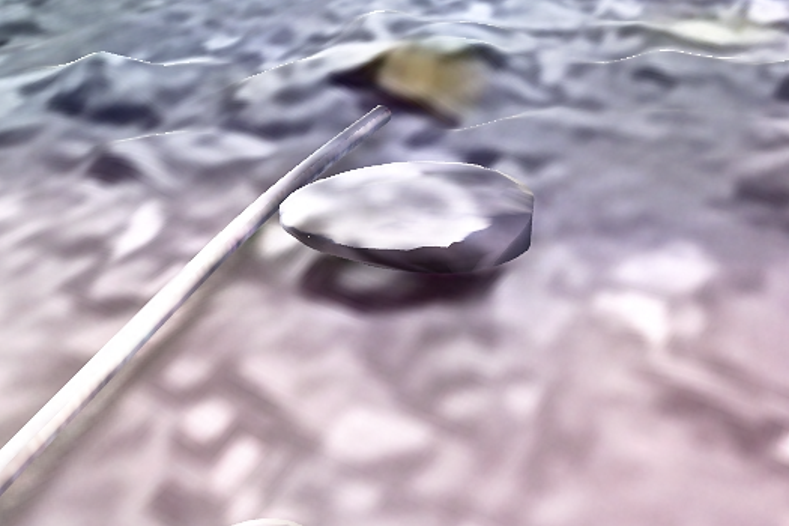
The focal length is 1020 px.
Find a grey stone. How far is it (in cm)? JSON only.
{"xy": [457, 217], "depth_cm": 21.9}
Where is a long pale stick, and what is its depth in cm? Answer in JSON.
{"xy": [60, 414], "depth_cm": 19.5}
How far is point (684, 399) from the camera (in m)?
0.208
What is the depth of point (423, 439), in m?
0.204
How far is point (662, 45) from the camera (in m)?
0.386
